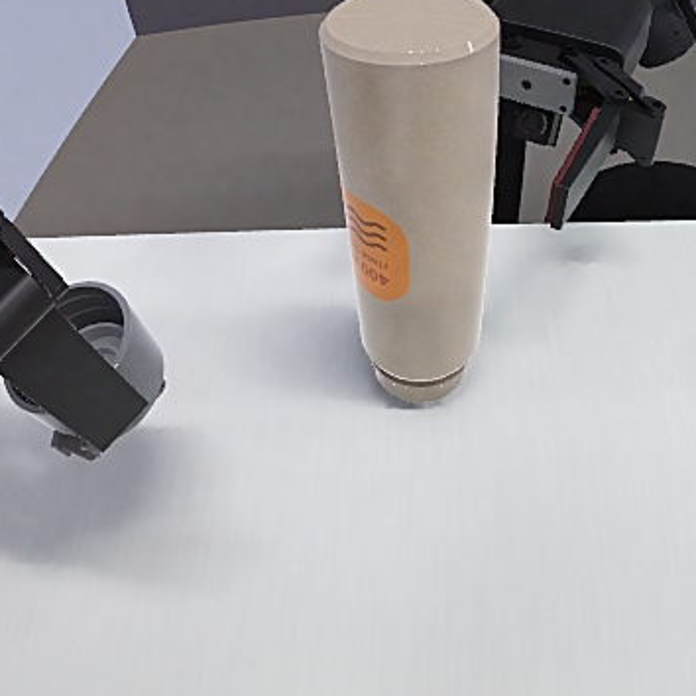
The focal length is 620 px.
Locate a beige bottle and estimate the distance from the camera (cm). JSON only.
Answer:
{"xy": [386, 132], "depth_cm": 17.4}

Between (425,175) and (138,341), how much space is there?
108 millimetres

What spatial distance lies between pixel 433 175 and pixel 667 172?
833 mm

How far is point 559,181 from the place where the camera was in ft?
0.758

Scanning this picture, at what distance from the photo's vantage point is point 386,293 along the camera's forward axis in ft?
0.774

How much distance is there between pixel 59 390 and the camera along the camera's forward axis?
15.8 cm

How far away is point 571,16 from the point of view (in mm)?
307

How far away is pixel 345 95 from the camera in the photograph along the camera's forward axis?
173 millimetres

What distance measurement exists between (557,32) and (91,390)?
11.60 inches

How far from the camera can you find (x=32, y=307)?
0.113 metres

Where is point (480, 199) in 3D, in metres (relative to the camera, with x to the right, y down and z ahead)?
(0.046, -0.050, 0.204)

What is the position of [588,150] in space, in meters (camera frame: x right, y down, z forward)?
(0.105, -0.081, 0.241)

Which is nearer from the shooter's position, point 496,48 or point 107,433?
point 496,48

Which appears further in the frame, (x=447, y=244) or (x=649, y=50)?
(x=649, y=50)

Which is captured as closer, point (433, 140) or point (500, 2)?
point (433, 140)

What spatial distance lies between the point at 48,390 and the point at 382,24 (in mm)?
143

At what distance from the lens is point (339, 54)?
0.530 feet

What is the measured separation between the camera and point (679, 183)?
2.696 feet
